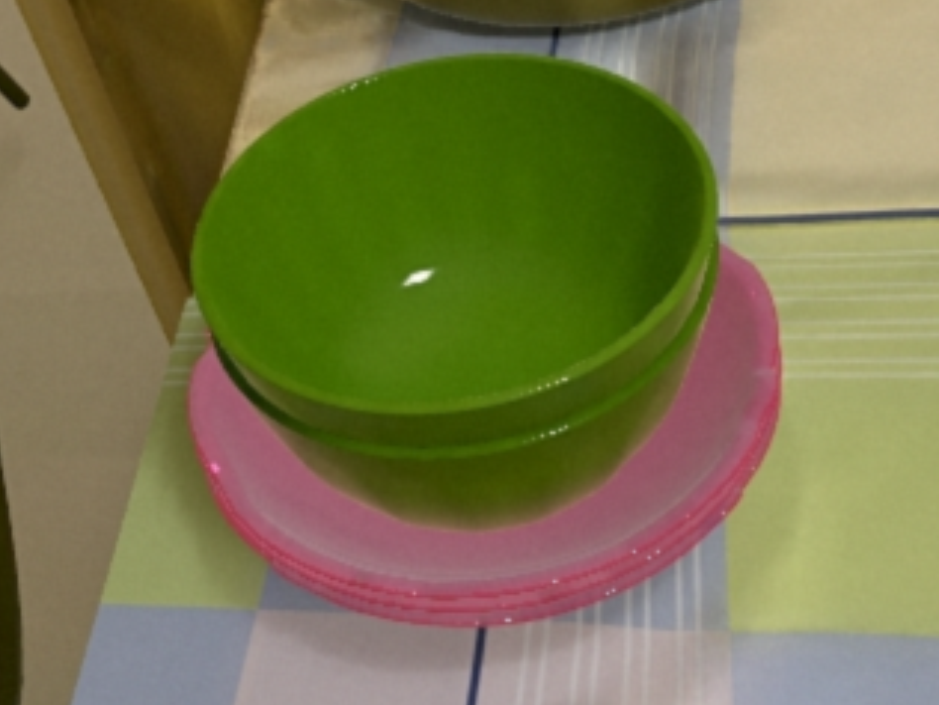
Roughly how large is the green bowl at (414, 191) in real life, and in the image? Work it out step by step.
Real size ≈ 14.9 cm
Opposite edges: (193, 249), (710, 249)
Size in the image = 710 − 193 = 517 px
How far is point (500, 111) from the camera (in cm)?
47.2
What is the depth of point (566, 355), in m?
0.464
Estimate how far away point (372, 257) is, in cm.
49.3
